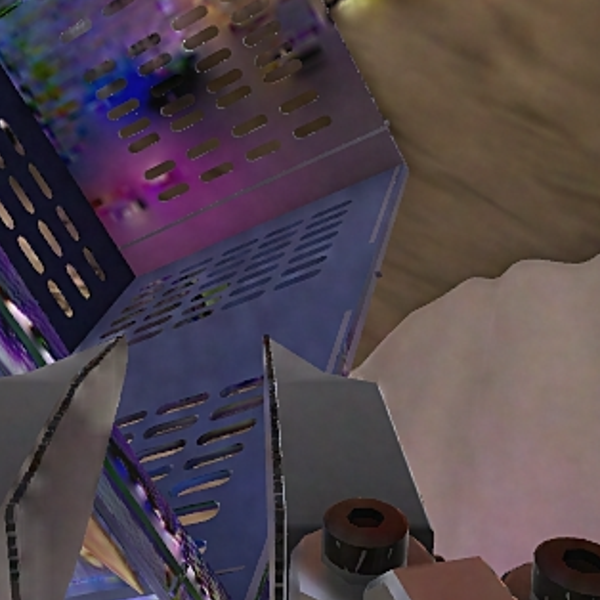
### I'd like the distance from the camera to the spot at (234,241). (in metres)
The distance from the camera to the spot at (234,241) is 0.658 meters.

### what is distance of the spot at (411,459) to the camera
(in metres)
Measured from the camera, the spot at (411,459) is 0.411 meters away.

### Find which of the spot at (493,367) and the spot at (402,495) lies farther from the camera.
Of the two, the spot at (493,367) and the spot at (402,495), the farther is the spot at (493,367).

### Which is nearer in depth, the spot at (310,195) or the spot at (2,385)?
Looking at the spot at (310,195) and the spot at (2,385), what sits nearer the lens is the spot at (2,385).

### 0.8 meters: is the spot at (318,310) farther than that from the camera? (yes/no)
no

